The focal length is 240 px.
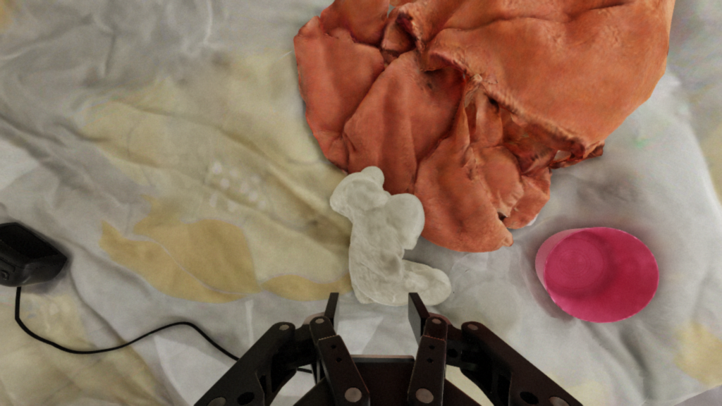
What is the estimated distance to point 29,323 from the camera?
1.210ft

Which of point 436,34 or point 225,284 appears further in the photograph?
point 225,284

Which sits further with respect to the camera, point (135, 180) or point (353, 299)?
point (135, 180)

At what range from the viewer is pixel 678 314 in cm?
29.2

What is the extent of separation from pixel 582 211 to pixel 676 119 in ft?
0.507

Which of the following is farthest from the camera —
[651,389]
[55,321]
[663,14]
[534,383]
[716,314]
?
[55,321]

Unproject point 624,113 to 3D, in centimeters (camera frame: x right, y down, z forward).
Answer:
(26.5, -9.1, 23.9)

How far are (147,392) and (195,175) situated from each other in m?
0.340

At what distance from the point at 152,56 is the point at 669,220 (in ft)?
2.364

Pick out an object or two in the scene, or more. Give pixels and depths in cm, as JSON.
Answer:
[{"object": "black cable", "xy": [17, 317], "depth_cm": 34.9}, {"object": "pink bowl", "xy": [579, 275], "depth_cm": 33.3}, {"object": "white plush toy", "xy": [390, 276], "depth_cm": 25.7}]

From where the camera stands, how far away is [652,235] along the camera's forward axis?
0.955 ft

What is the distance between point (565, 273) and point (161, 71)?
66.5 centimetres

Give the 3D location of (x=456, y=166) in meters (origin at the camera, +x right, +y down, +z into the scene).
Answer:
(0.108, -0.041, 0.267)

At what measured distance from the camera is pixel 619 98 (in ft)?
0.768

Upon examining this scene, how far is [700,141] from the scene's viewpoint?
0.938 ft

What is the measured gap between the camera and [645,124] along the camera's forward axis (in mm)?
307

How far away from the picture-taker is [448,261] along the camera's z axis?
334 millimetres

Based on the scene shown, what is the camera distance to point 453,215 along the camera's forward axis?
291mm
